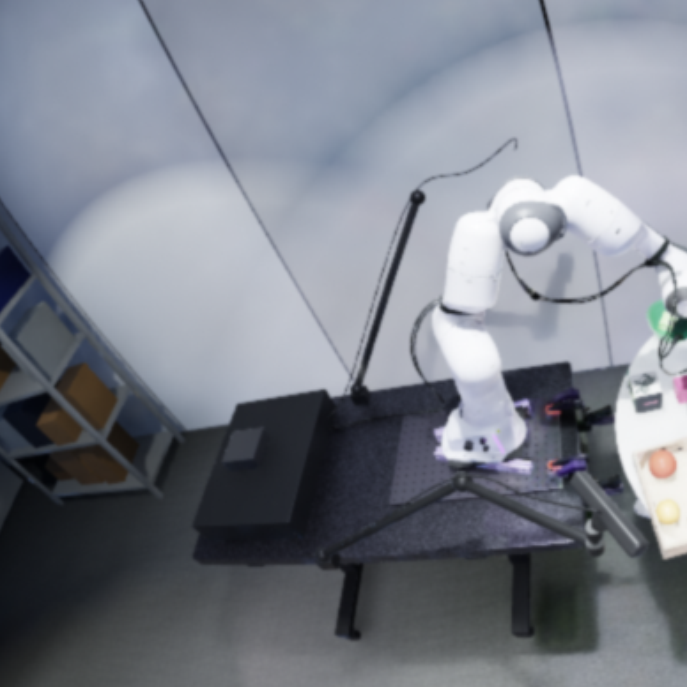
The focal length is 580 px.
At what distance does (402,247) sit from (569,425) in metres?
0.679

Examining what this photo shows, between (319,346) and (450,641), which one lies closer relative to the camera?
(450,641)

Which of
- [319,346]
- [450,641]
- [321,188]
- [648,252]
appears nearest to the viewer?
[648,252]

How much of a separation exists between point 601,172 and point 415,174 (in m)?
0.665

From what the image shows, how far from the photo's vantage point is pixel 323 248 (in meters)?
2.349

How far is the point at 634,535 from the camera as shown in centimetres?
71.2

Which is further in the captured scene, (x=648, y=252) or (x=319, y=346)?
(x=319, y=346)

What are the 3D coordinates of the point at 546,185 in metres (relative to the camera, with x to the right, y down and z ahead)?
(0.704, -0.582, 1.933)

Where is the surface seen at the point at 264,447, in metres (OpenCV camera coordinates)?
(-0.241, 0.305, 1.712)

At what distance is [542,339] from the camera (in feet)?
7.975

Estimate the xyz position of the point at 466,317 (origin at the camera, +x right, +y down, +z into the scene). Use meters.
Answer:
(0.264, -0.057, 1.227)

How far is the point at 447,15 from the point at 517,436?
1300 mm

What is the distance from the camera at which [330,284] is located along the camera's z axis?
247.0 centimetres

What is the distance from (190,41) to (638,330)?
2133 mm

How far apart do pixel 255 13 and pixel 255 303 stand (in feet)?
4.243

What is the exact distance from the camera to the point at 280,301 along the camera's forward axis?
2.597m

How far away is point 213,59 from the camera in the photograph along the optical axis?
6.109ft

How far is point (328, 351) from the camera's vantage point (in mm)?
2757

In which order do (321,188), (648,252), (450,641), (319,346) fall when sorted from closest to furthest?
1. (648,252)
2. (450,641)
3. (321,188)
4. (319,346)

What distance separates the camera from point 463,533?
4.356ft

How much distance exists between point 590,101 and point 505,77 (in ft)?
0.962

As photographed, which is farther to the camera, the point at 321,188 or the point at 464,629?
the point at 321,188

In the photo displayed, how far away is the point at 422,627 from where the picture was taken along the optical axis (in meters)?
1.960
